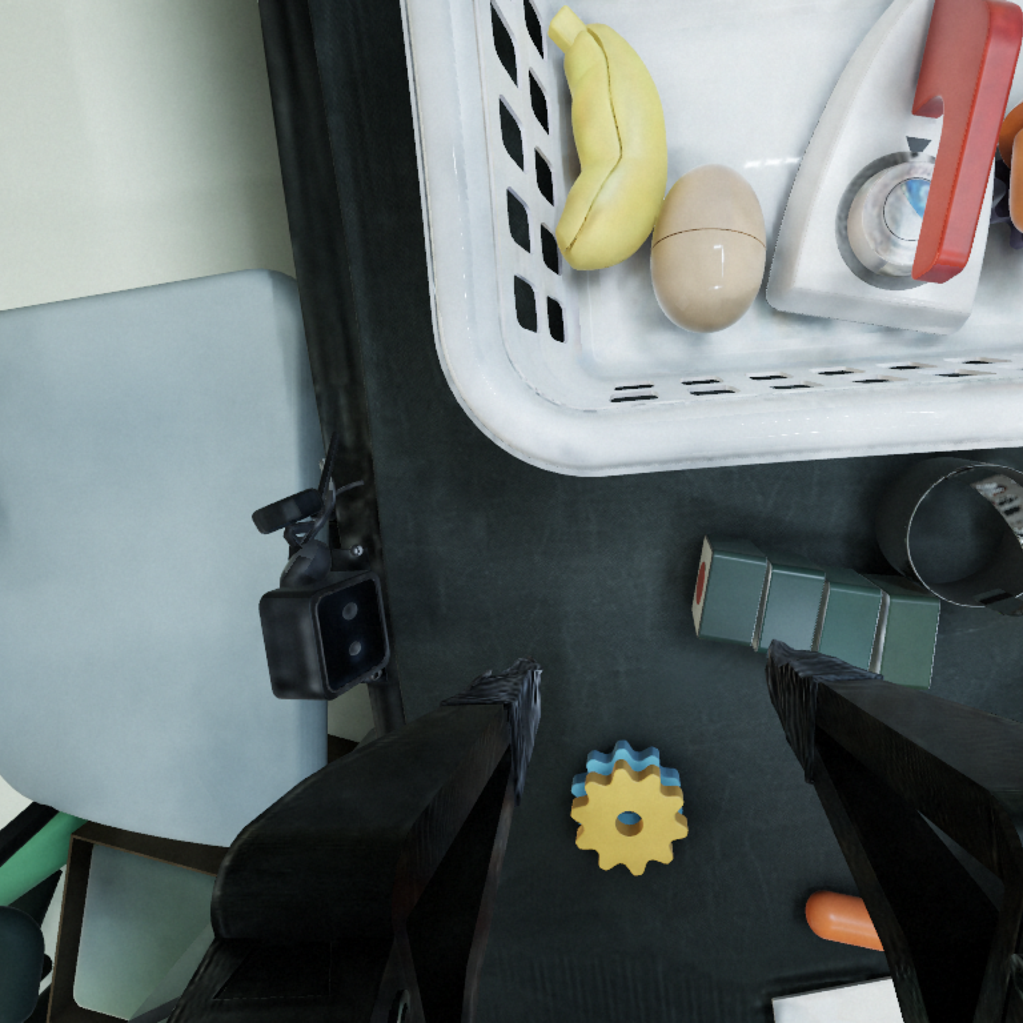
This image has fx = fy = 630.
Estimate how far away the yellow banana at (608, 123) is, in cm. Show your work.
Real span ≈ 8.4 cm
Opposite edges: (604, 24), (614, 264)
Span in the image = √((614 − 604)² + (264 − 24)²) = 240 px
Distance from the camera = focal length × real span ÷ span in the image = 630 × 8.4 ÷ 240 = 22.1 cm
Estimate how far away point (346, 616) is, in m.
0.266
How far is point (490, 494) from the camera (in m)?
0.286
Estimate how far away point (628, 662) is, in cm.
29.5
